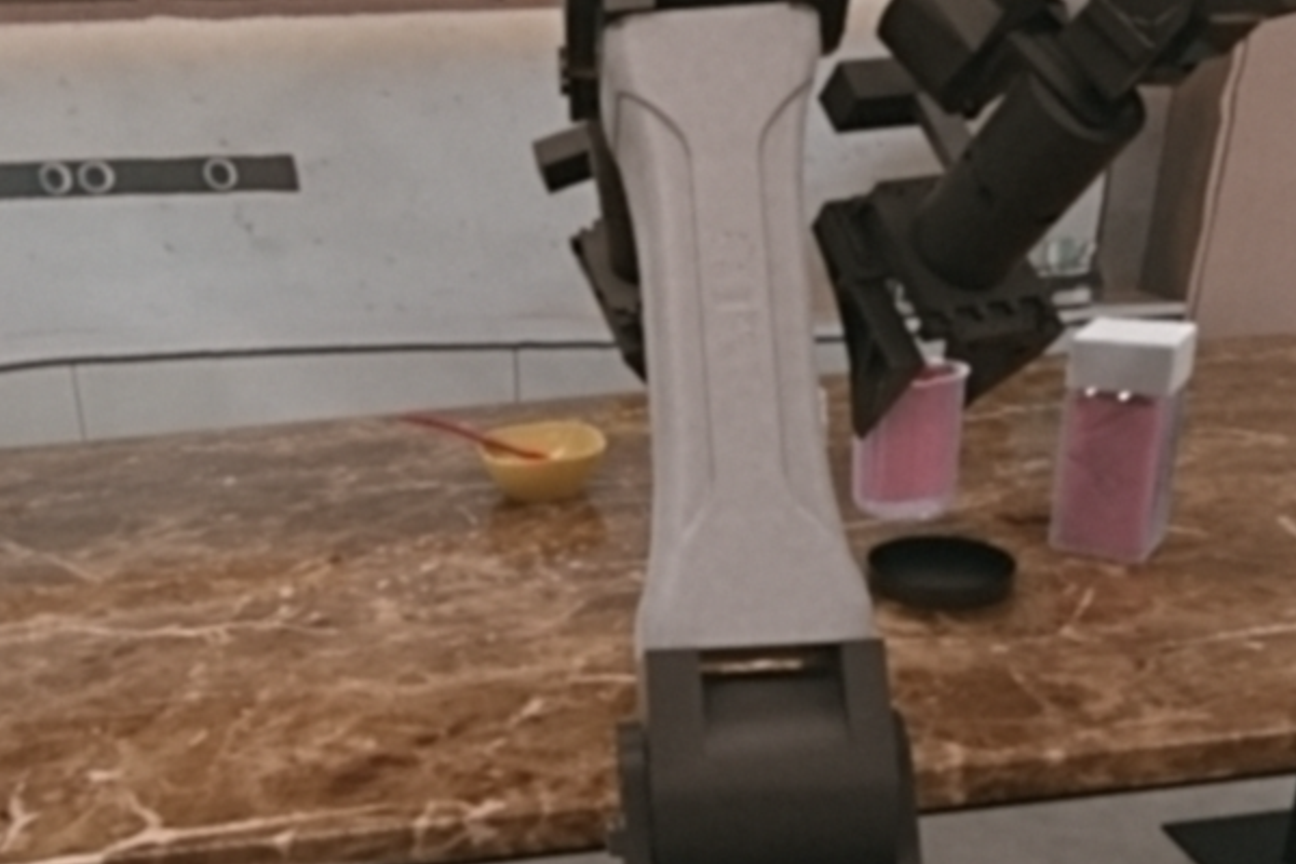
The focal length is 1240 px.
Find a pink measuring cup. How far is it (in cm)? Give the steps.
Position in the image: (886, 467)
Opposite edges: (868, 434), (958, 443)
Span in pixels = √((958 - 868)² + (443 - 434)²) = 90 px
Real span ≈ 5.0 cm
Distance from the camera = focal length · real span / span in pixels = 1240 · 5.0 / 90 = 68.9 cm
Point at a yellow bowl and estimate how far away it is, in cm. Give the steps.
Position in the image: (562, 439)
Opposite edges: (486, 467), (602, 454)
Span in pixels = √((602 - 486)² + (467 - 454)²) = 117 px
Real span ≈ 8.6 cm
Distance from the camera = focal length · real span / span in pixels = 1240 · 8.6 / 117 = 91.1 cm
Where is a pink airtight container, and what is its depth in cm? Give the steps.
Position in the image: (1104, 441)
Opposite edges: (1101, 557), (1126, 393)
Span in pixels = √((1126 - 1101)² + (557 - 393)²) = 166 px
Real span ≈ 10.3 cm
Distance from the camera = focal length · real span / span in pixels = 1240 · 10.3 / 166 = 76.9 cm
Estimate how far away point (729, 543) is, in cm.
34.8
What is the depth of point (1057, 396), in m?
1.09
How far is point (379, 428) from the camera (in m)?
1.14
